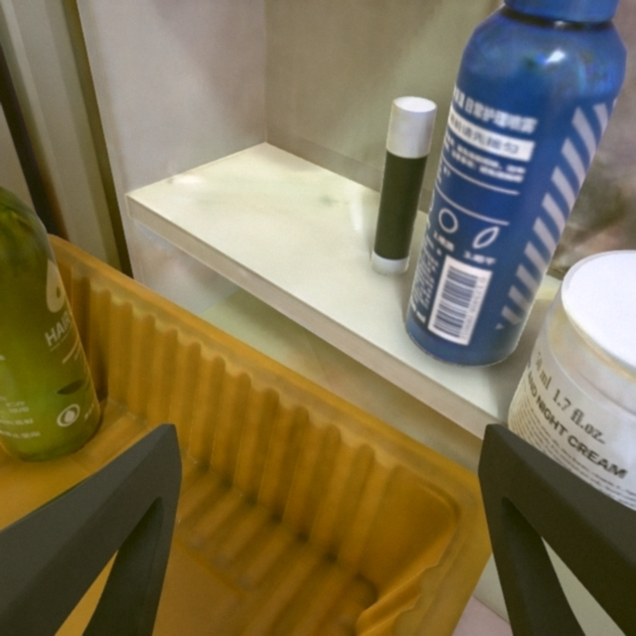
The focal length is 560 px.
Between pixel column 117, row 344 and the blue spray bottle at column 524, row 103, the lens is nearest to the blue spray bottle at column 524, row 103.
Along the optical axis, pixel column 178, row 239 is offset behind pixel column 189, row 589 by 34 mm.
The scene depth at the lip balm stick at column 398, row 196 is 208 mm.
Of pixel column 258, row 188 and pixel column 628, row 589, the more remote from the camera is pixel column 258, row 188.
Looking at pixel column 176, row 535 and pixel column 422, row 282, what sits nearer the lens is pixel column 422, row 282.
The direct distance between pixel column 117, row 344 and the blue spray bottle at column 524, row 103 works out to 213 mm.
